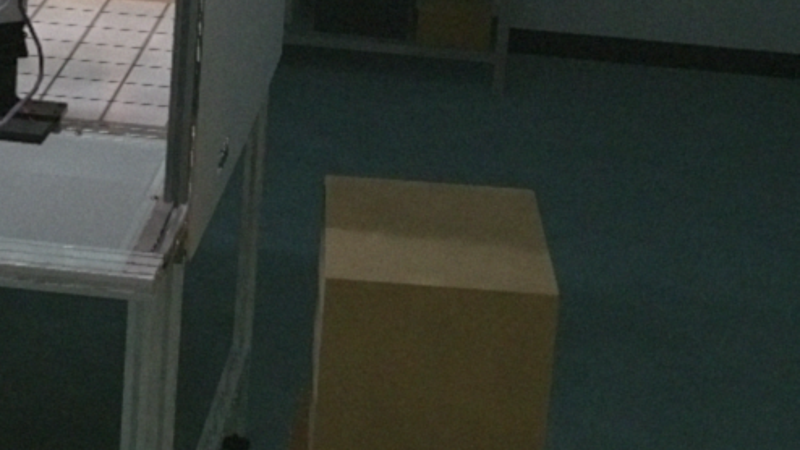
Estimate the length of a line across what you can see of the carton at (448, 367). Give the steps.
Physical size ≈ 28.7 cm
Endpoints: (312, 355), (551, 377)
Apparent size = √((551 - 312)² + (377 - 355)²) = 240 px
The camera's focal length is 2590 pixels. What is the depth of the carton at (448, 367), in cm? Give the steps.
Depth = focal length × physical size / apparent size = 2590 × 28.7 / 240 = 309.7 cm
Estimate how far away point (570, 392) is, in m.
4.79
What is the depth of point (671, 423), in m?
4.67
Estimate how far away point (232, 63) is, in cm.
358.4
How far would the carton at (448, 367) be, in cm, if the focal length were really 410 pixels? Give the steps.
Depth = focal length × physical size / apparent size = 410 × 28.7 / 240 = 49.0 cm
